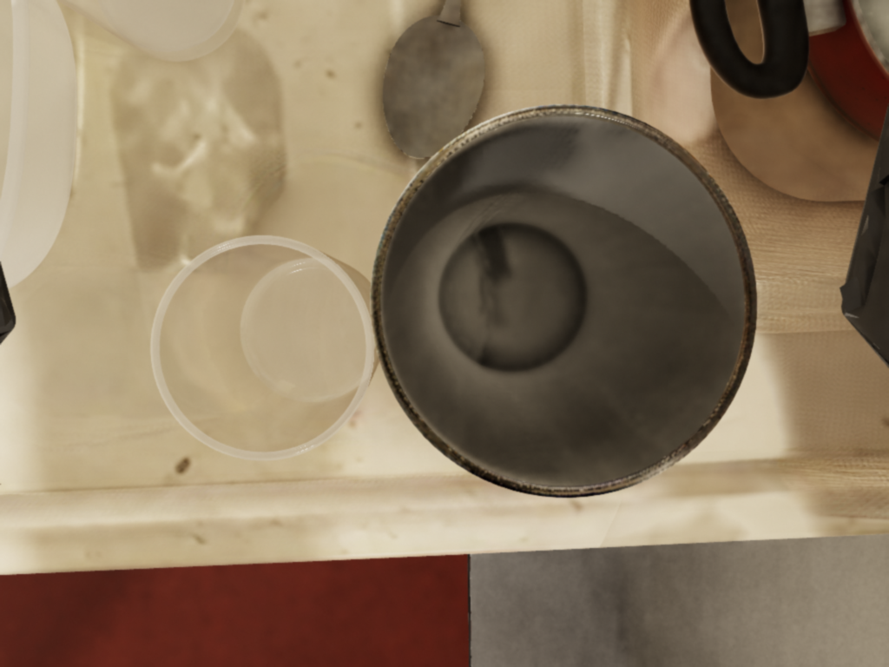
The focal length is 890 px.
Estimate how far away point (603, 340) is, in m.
0.317
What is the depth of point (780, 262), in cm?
40.5
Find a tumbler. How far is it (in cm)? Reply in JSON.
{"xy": [569, 283], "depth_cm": 35.7}
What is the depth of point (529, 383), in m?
0.330
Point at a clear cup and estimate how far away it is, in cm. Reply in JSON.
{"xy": [255, 326], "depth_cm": 36.5}
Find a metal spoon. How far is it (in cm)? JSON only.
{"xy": [424, 89], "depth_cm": 36.7}
